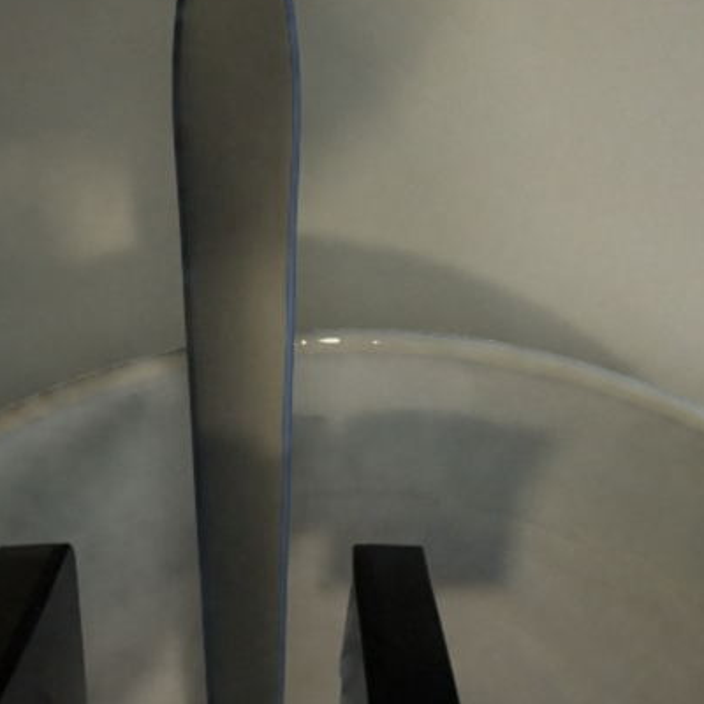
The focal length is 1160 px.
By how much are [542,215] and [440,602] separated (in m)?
0.07

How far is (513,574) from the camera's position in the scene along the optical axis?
16.6 cm

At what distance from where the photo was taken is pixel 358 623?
0.10 meters

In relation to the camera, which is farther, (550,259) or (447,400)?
(550,259)

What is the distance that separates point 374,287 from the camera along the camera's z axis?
190mm

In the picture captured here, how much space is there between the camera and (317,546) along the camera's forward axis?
0.17 metres

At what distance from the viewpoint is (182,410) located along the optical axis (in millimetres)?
142

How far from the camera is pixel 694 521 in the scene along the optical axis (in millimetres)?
149

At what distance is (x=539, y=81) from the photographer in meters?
0.20

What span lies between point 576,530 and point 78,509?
0.07 m

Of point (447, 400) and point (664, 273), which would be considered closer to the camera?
point (447, 400)

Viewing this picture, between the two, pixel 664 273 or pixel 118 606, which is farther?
pixel 664 273

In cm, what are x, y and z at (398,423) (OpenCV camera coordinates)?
(0.6, 0.9, 15.0)

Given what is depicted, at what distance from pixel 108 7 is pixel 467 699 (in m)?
0.13

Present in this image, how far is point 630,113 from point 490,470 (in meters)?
0.07

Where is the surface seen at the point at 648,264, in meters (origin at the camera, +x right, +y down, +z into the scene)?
(0.048, -0.014, 0.191)

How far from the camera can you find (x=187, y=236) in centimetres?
12.6
